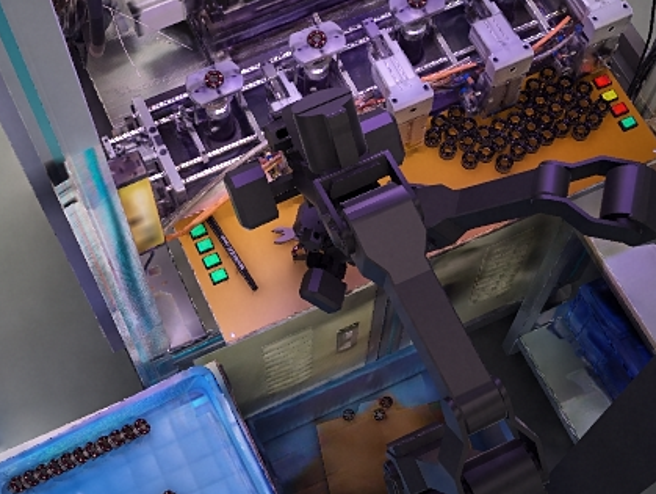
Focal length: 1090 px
depth to pixel 124,99 = 1.89 m
depth to pixel 627,283 = 1.79 m
depth to pixel 296,356 = 2.02 m
depth to pixel 287,49 = 1.69 m
depth to pixel 479,173 = 1.63 m
depth to pixel 279,430 = 2.35 m
